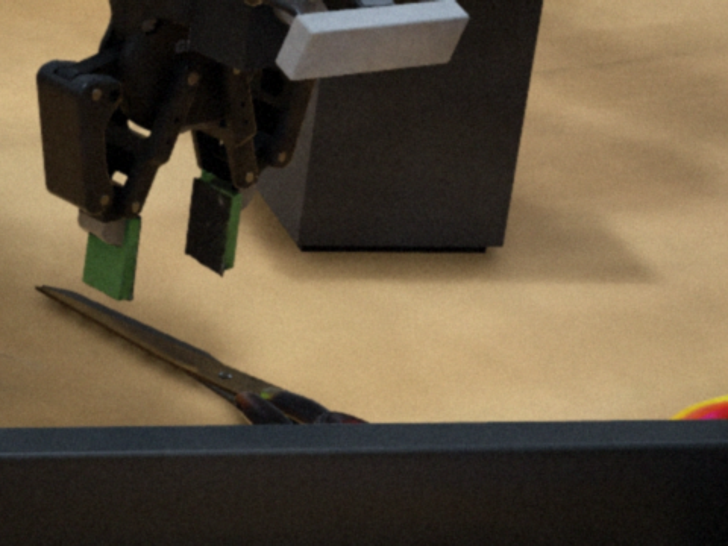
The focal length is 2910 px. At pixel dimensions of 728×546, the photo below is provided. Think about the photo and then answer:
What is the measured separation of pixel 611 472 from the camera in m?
1.167

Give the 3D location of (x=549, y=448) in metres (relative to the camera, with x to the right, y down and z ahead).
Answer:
(0.074, 0.069, 1.154)

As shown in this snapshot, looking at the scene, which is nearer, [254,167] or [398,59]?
[398,59]

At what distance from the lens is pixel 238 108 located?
3.916ft

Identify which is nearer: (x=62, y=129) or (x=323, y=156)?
(x=62, y=129)

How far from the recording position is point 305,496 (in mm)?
1128

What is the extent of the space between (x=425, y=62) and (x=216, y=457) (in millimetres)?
172

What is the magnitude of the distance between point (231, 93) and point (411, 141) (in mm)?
369

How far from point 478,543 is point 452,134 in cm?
43.2

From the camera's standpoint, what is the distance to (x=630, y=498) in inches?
46.25

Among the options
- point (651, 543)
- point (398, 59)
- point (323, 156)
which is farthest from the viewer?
point (323, 156)

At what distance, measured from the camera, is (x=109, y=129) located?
1.180m

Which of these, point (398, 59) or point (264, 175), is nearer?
point (398, 59)

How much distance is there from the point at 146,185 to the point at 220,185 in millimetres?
57

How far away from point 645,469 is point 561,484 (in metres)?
0.036

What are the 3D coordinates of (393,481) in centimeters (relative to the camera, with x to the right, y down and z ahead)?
(1.2, 8.2, 113.8)

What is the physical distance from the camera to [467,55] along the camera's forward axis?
153.7 cm

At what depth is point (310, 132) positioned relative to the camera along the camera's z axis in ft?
5.026

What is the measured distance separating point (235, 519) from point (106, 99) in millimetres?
172

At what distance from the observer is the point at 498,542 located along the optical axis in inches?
45.83

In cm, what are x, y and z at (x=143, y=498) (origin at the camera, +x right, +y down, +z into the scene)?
(-8.4, 8.6, 110.7)

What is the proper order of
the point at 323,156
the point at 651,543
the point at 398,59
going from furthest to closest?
the point at 323,156 > the point at 651,543 > the point at 398,59

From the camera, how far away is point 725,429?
3.903ft
